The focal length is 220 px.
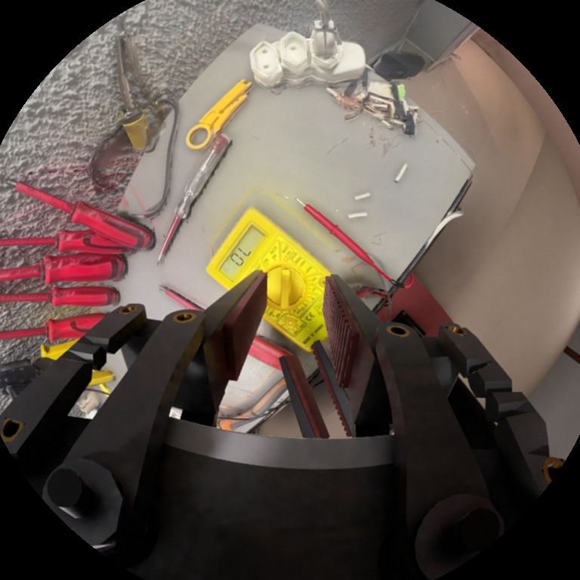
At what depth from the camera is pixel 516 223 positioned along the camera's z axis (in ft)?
2.376

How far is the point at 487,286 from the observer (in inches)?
33.20

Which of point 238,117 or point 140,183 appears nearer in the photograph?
point 238,117

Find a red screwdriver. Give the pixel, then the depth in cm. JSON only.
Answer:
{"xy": [62, 297], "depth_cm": 14.8}

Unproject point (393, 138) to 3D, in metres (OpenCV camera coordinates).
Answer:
(0.097, -0.143, 0.161)

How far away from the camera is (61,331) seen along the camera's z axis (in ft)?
0.511

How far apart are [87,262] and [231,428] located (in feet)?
0.847

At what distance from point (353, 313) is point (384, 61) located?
103.1 cm

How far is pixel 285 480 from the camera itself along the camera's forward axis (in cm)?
2.0

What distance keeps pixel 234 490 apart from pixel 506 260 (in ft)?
4.640

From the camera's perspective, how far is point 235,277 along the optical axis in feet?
0.619

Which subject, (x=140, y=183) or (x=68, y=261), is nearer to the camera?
(x=68, y=261)

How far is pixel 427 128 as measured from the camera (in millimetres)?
153

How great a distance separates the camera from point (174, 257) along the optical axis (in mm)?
209

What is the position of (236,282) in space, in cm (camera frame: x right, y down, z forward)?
(-4.6, -0.7, 18.8)

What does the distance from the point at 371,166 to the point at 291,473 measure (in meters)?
0.216

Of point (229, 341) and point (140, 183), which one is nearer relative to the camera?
point (229, 341)

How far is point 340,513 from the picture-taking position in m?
0.015
